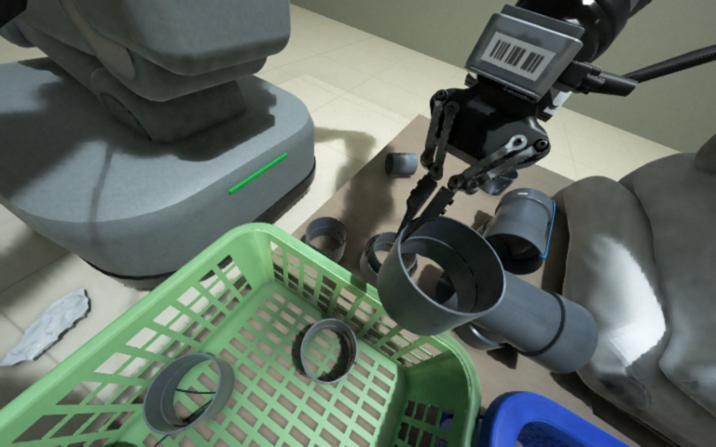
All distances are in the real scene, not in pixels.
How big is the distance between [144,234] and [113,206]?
0.053 metres

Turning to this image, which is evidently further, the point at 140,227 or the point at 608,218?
the point at 608,218

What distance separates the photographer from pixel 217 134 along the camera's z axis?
42.5cm

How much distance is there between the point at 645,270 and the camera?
1.203 feet

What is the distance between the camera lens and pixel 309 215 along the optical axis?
67.1 centimetres

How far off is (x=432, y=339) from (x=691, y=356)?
1.039ft

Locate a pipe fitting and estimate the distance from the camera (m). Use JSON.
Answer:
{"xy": [516, 214], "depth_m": 0.435}

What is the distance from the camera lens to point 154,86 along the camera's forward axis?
0.272m

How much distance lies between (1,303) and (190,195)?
458 millimetres

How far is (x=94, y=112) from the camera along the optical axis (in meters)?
0.398

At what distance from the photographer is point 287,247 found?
28.0 centimetres

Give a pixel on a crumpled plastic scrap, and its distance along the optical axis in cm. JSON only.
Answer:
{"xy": [57, 324], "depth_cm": 39.7}

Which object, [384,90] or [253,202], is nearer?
[253,202]

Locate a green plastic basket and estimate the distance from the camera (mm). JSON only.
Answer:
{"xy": [255, 262], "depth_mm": 326}

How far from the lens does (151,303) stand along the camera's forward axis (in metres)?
0.210

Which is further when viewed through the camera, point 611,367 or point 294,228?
point 294,228

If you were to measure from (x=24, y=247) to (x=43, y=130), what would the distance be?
0.330 metres

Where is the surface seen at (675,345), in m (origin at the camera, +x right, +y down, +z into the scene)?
(0.412, 0.159, 0.282)

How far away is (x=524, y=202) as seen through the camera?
18.08 inches

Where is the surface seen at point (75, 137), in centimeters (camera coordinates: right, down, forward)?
(-46.2, -14.1, 35.5)

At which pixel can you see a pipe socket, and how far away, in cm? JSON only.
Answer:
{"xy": [453, 236], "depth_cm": 22.2}
